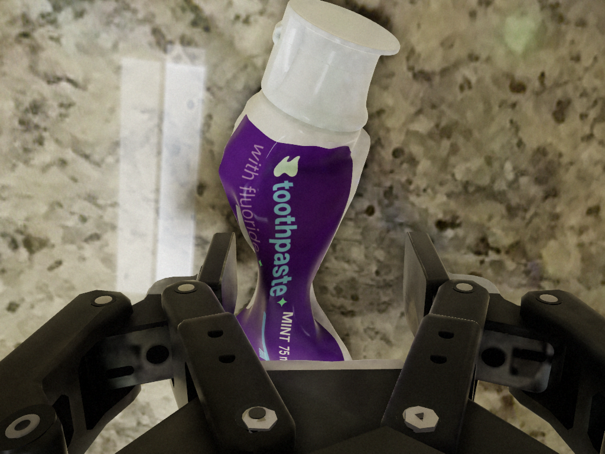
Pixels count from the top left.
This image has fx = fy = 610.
The purple toothpaste tube at <277, 146> lies at roughly 163mm from the camera.
The range from the camera to point <422, 118> is 190mm.
Between point <324, 330> and point <224, 341>, the one more in the foreground is point <224, 341>.
In this photo, of point <277, 308> and point <442, 385>, the more distant one is point <277, 308>.
Point <318, 402> is at a depth of 111mm.
